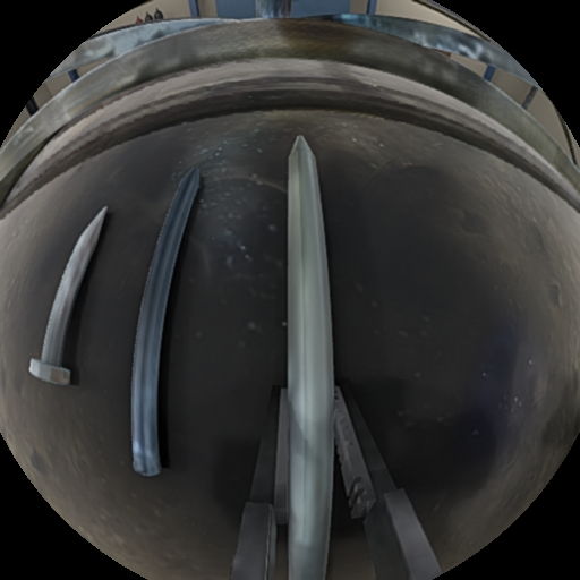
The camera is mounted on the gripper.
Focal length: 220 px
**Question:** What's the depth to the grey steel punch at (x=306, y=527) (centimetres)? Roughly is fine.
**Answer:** About 5 centimetres.

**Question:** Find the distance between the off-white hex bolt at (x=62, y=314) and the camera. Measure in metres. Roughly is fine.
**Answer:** About 0.10 metres.

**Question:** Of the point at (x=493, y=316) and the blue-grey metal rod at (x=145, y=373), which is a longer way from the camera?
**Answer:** The point at (x=493, y=316).

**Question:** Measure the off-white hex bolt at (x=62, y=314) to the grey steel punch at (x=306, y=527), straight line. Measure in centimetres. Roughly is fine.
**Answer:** About 19 centimetres.

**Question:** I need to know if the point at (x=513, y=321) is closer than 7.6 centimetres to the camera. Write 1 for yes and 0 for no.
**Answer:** 0

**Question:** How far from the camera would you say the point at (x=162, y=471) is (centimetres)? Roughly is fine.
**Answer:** About 8 centimetres.

